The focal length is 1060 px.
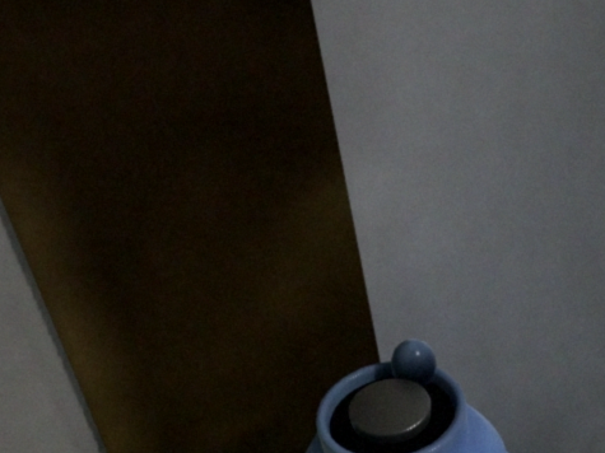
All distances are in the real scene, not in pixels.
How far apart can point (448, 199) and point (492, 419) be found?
7.05 inches

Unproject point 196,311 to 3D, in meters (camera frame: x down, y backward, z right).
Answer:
(0.048, -0.599, -0.059)

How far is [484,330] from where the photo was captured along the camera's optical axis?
670 millimetres

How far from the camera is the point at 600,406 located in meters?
0.731

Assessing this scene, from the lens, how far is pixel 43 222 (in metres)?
0.550

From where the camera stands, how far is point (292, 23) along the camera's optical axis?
53.6 cm

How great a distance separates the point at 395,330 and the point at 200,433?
0.135m

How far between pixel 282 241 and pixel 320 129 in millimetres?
68

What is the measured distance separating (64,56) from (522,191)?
27.4 cm

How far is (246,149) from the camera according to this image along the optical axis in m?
0.561

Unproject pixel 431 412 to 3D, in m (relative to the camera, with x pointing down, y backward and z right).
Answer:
(0.091, -0.512, 0.063)

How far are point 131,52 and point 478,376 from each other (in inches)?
12.36

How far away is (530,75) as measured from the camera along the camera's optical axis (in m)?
0.593

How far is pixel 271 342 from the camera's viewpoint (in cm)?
62.2

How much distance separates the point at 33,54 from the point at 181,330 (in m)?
0.175

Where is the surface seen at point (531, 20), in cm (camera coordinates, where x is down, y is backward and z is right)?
(-11.1, -57.8, 12.4)

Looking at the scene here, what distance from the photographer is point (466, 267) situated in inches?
25.31

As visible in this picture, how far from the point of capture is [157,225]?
0.568 meters
